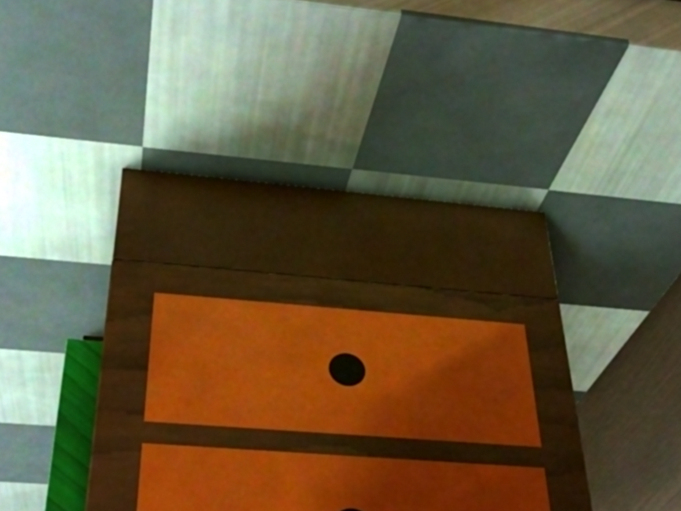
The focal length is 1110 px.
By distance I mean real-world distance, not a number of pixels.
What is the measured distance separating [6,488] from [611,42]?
0.571 feet

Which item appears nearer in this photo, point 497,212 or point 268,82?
point 268,82

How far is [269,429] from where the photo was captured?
5.50 inches

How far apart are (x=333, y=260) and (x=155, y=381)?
32mm

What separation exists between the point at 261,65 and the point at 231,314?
0.108 ft

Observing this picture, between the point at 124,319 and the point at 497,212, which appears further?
the point at 497,212

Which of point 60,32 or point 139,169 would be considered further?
point 139,169

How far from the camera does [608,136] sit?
0.513 ft

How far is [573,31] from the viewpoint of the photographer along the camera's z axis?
0.141 m

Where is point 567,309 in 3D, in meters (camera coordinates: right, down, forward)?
(0.040, 0.009, 0.194)

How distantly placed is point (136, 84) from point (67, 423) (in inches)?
2.04

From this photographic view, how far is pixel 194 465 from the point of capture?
0.443ft

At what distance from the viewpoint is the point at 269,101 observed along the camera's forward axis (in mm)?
149

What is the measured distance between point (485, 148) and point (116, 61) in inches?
2.07

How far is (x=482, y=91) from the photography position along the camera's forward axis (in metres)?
0.148

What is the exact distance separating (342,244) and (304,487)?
1.50 inches

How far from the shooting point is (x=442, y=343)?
0.152 m

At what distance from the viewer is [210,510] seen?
132mm

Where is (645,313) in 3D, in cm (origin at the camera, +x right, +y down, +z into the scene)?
(5.4, 1.0, 19.6)

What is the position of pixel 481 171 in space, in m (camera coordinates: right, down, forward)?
(0.021, -0.012, 0.162)

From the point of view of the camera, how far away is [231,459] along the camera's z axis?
136 millimetres
